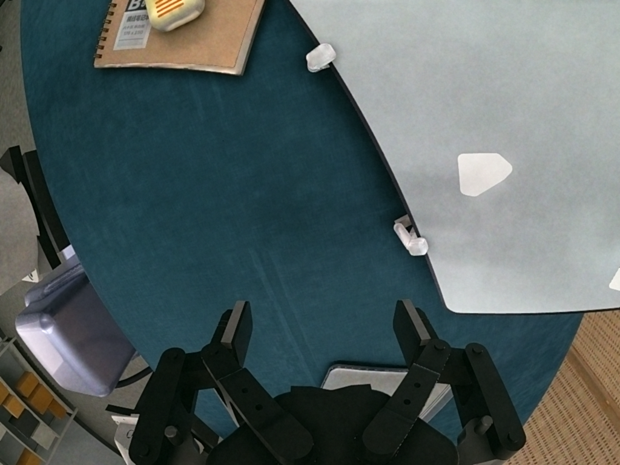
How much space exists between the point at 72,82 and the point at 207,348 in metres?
0.286

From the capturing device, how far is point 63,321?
30.0 cm

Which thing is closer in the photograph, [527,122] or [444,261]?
[527,122]

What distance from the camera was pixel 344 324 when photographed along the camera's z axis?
0.266m

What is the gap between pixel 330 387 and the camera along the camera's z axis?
0.951ft

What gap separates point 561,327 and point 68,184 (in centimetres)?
72.1

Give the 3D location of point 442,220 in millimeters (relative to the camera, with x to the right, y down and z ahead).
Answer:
(88, -8, 164)

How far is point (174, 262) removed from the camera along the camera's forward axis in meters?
0.239

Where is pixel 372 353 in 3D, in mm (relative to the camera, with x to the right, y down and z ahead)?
(72, 140, 284)

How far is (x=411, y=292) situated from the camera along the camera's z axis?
0.821 feet

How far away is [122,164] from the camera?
20.1cm

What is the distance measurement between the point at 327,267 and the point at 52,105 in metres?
0.343

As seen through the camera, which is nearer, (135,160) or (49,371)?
(135,160)

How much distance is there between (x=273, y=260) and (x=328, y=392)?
15.7cm

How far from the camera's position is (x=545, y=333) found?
0.959ft

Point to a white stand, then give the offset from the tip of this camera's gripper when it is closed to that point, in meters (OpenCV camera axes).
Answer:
[414,245], offset (0.065, -0.036, 0.022)

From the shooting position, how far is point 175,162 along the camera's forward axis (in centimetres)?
20.2

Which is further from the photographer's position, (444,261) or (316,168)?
(316,168)
